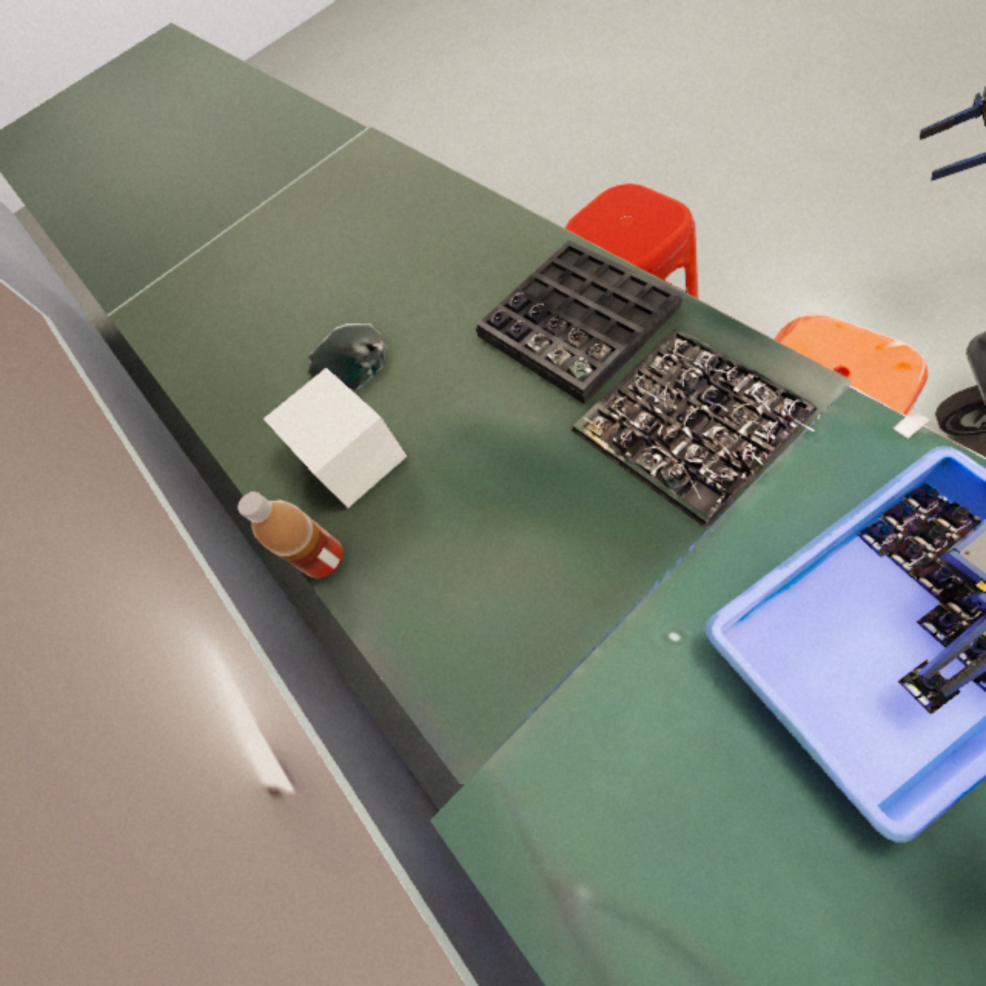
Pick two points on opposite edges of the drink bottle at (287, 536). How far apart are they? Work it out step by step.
True span ≈ 6.4 cm
Opposite edges: (276, 554), (303, 513)
Span in the image = √((303 - 276)² + (554 - 513)²) = 49 px
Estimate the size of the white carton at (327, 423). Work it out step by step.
True span ≈ 18.2 cm
Opposite edges: (297, 391), (379, 480)
Span in the image = √((379 - 297)² + (480 - 391)²) = 121 px
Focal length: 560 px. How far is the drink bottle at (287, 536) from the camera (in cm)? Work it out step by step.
Distance = focal length × true span / span in the image = 560 × 6.4 / 49 = 73.1 cm
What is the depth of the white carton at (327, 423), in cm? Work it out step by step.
Distance = focal length × true span / span in the image = 560 × 18.2 / 121 = 84.2 cm
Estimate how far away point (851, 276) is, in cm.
178.1
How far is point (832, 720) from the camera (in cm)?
61.2
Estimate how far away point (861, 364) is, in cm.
110.7
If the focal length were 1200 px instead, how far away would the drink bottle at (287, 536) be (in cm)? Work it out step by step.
Distance = focal length × true span / span in the image = 1200 × 6.4 / 49 = 156.7 cm
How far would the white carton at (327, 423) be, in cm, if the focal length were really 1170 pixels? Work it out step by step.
Distance = focal length × true span / span in the image = 1170 × 18.2 / 121 = 176.0 cm
